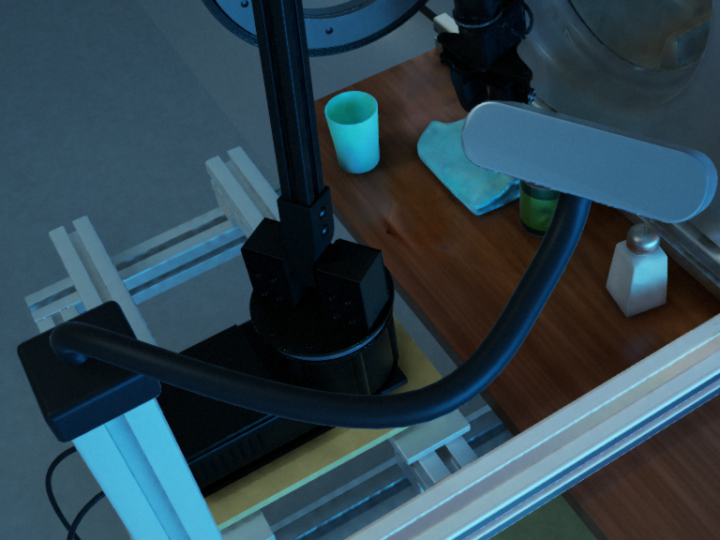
How much distance separates the camera from the white shaker located at [631, 257]? A rough figure will do.
Roughly 77 cm from the viewpoint.
Quick one: depth of the turquoise cup located at [344, 115]? A rough figure will do.
Roughly 95 cm from the viewpoint.
What's the range from the camera to the spot at pixel [134, 494]? A rough figure will do.
The depth is 45 cm.
